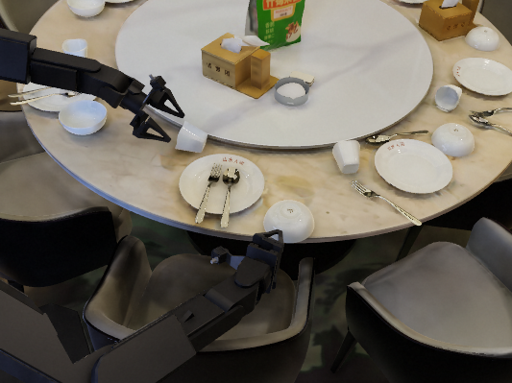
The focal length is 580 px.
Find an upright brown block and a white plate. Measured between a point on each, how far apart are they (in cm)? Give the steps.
Upright brown block: at (258, 59), depth ≈ 157.7 cm
White plate: at (402, 161), depth ≈ 152.0 cm
Offset across the image ≈ 47.8 cm
Depth offset = 157.7 - 152.0 = 5.7 cm
Distance = √(offset across the image² + depth offset²) = √(47.8² + 5.7²) = 48.1 cm
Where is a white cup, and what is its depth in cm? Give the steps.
Position in the image: (192, 137)
Edges: (178, 134), (206, 141)
Span in pixels = √((206 - 178)² + (141 - 134)²) = 29 px
Physical span ≈ 7.1 cm
Depth = focal length · physical span / span in pixels = 580 · 7.1 / 29 = 142.0 cm
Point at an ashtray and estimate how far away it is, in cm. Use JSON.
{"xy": [295, 96], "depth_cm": 161.5}
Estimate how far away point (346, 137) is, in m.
1.535
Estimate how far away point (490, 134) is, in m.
1.641
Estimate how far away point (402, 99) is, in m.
1.682
